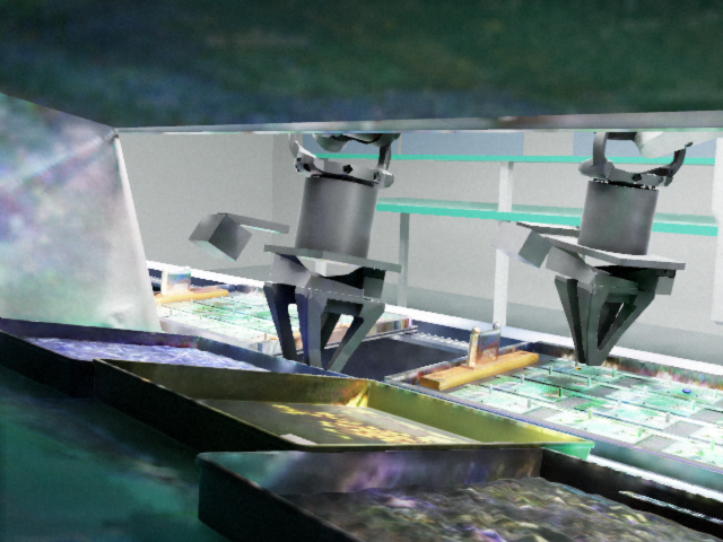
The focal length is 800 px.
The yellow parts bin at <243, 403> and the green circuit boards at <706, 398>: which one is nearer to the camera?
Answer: That would be the yellow parts bin.
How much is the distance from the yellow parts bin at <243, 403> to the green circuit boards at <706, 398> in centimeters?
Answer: approx 38.3 cm
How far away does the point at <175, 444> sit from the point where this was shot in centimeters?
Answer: It's roughly 33.7 cm from the lens.
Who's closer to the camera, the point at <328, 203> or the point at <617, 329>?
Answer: Pretty sure it's the point at <328, 203>.
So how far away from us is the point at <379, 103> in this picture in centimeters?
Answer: 40.9 cm, roughly.
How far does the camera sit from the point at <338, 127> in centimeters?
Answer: 47.2 cm.
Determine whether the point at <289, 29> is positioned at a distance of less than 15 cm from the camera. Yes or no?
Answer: no
